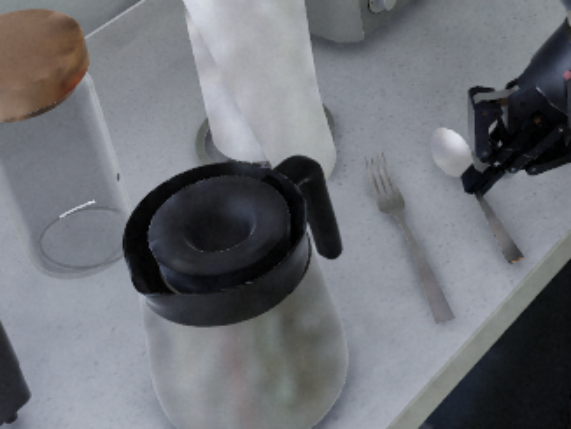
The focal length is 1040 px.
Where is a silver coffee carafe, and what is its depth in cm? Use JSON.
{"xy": [233, 393], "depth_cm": 73.4}
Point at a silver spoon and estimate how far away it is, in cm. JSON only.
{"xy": [445, 156], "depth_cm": 96.5}
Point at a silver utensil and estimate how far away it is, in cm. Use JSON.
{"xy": [433, 289], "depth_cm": 87.0}
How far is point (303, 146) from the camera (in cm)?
96.4
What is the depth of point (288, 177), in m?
0.756
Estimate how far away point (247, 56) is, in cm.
90.0
